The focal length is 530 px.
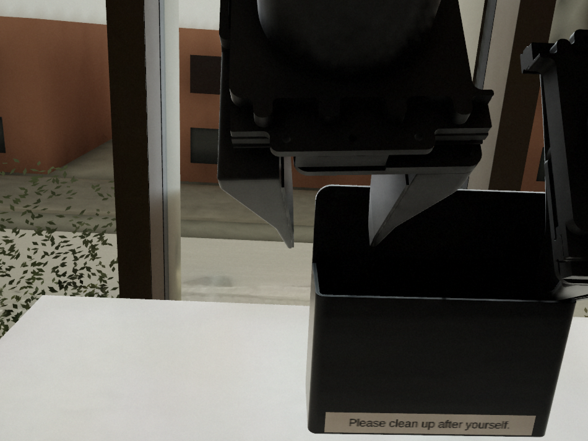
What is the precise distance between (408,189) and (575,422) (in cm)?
31.2

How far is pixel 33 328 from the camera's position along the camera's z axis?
1.568 ft

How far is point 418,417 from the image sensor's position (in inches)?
10.64

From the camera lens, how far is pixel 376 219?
9.07 inches

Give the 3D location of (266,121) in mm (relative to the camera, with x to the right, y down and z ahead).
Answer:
(-8, -30, 159)

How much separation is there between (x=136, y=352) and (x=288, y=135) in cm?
34.7

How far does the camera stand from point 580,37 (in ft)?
0.692

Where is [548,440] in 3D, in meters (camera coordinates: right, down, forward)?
(0.178, 0.154, 0.374)

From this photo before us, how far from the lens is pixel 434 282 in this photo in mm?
285

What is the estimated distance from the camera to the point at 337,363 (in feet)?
0.848

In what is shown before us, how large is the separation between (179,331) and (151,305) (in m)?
0.058

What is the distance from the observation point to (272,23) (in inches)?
6.12

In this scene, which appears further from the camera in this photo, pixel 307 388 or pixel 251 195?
pixel 307 388

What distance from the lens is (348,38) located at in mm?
144

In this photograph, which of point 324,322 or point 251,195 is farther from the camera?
point 324,322

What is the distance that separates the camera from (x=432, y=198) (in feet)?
0.636

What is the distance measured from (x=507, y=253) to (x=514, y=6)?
90.7 cm

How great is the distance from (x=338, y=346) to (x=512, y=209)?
11.3cm

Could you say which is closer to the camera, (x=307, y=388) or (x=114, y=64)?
(x=307, y=388)

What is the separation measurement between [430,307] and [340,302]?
42mm

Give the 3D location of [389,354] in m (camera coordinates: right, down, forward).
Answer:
(0.046, 0.064, 0.257)

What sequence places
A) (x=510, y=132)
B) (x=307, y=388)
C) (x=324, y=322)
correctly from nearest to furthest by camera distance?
(x=324, y=322) < (x=307, y=388) < (x=510, y=132)

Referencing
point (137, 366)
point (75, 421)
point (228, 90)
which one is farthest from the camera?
point (137, 366)
